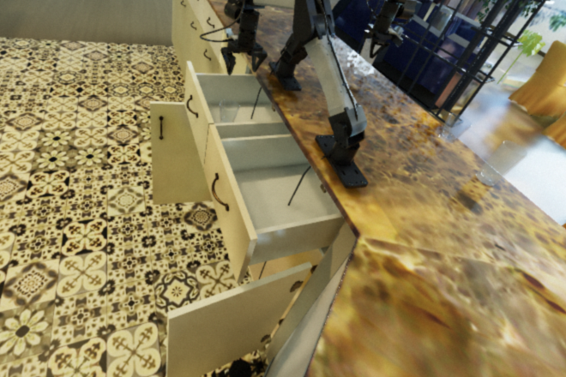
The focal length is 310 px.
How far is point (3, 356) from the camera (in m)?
1.162
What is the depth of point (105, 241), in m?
1.580
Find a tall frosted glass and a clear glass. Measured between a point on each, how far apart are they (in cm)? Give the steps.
Tall frosted glass: at (514, 155), depth ≈ 86.1 cm
Clear glass: at (453, 123), depth ≈ 103.8 cm
Offset in the image plane ≈ 12.1 cm
Depth offset = 103.8 − 86.1 = 17.7 cm
Total distance = √(offset in the image plane² + depth offset²) = √(12.1² + 17.7²) = 21.4 cm
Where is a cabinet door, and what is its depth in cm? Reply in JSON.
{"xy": [192, 356], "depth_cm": 95.8}
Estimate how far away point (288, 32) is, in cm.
161.4
